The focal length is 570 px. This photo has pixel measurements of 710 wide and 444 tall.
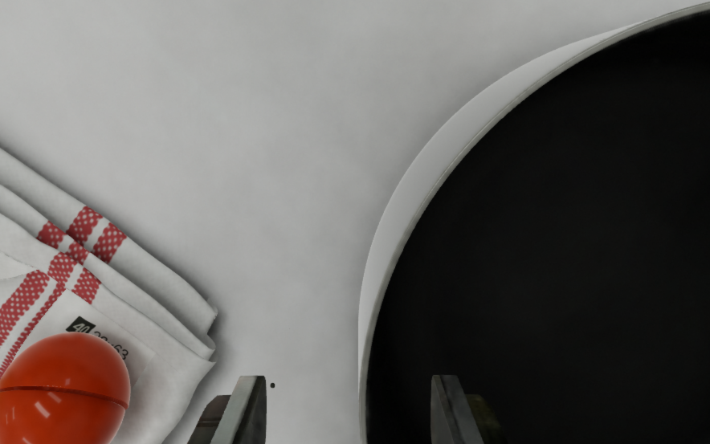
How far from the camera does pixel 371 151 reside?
0.266 metres

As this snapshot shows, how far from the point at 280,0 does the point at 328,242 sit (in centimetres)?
11.2

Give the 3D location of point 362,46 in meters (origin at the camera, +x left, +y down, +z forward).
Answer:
(-0.003, -0.079, 0.257)

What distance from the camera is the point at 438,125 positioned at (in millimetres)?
263

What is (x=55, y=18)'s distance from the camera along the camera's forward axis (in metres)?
0.257

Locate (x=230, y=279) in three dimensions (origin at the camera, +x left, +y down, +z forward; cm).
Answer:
(6.0, 2.8, 27.8)

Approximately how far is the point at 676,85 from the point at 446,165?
0.151 metres

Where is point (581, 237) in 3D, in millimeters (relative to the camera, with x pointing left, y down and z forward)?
(-106, 7, 268)

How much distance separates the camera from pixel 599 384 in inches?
11.09

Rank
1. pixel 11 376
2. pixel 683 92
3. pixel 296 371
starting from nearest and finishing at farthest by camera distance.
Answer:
pixel 11 376 < pixel 683 92 < pixel 296 371

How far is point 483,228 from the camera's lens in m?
0.268

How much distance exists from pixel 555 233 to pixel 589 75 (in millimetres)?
72

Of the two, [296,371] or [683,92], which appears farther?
[296,371]

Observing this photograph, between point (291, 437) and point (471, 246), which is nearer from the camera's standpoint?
point (471, 246)

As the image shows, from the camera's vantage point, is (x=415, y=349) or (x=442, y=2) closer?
(x=442, y=2)

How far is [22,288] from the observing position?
261 millimetres

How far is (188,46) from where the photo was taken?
10.16 inches

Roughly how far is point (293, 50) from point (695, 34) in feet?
0.535

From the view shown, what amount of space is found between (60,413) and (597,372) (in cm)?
23.7

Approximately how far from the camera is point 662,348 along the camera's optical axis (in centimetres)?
27.8

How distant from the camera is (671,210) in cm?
26.5

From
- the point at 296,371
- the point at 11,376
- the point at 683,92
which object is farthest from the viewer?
the point at 296,371

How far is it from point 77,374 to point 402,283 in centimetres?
14.1
